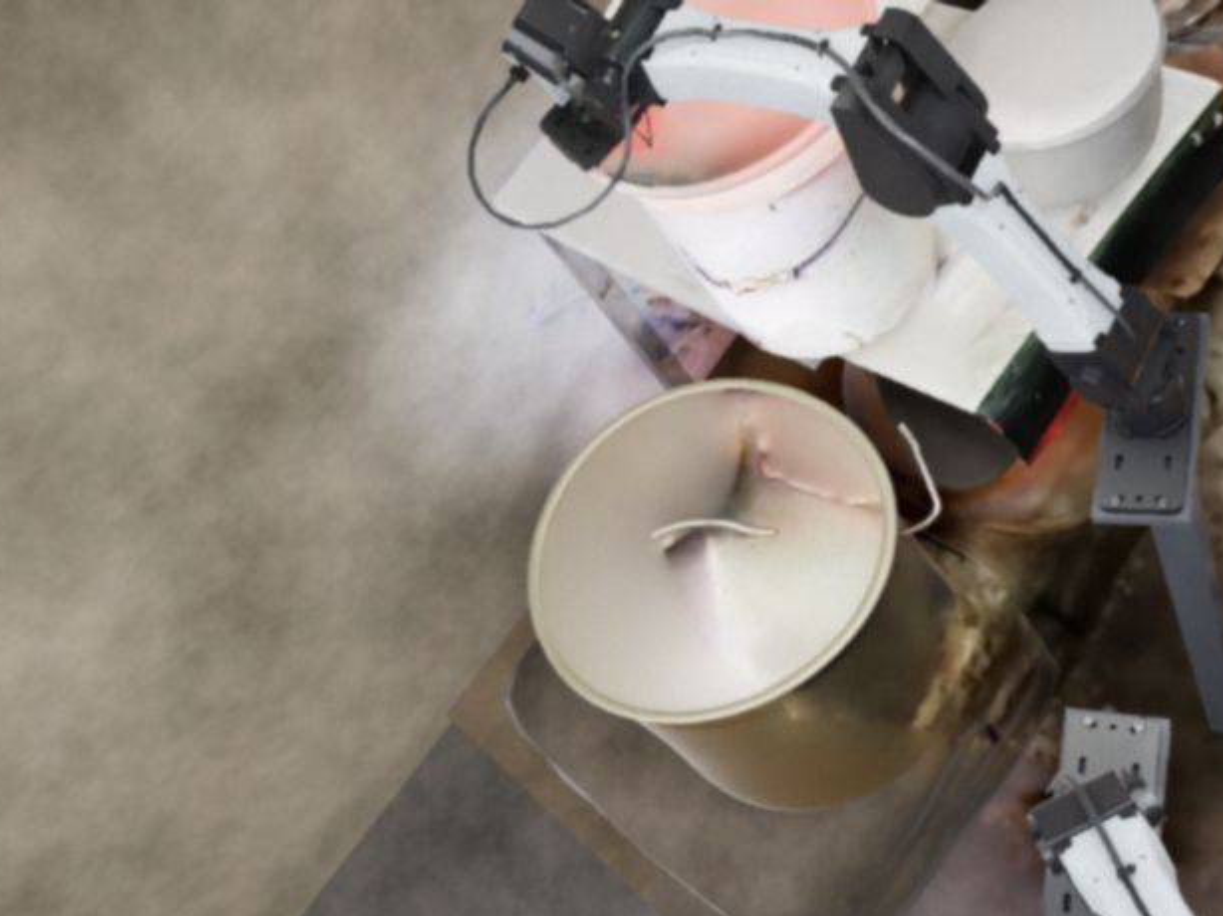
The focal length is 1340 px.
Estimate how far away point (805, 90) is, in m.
0.98
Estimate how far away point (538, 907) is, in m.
2.28
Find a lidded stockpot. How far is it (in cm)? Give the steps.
Pixel: (708, 486)
Edges: (547, 657), (870, 442)
Apparent span = √((870 - 547)² + (657 - 442)²) = 388 px
Physical span ≈ 44.6 cm
Depth = focal length × physical span / apparent span = 1340 × 44.6 / 388 = 154.0 cm
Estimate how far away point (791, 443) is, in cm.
154.2
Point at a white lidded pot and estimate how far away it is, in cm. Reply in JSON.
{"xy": [1094, 176], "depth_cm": 146.2}
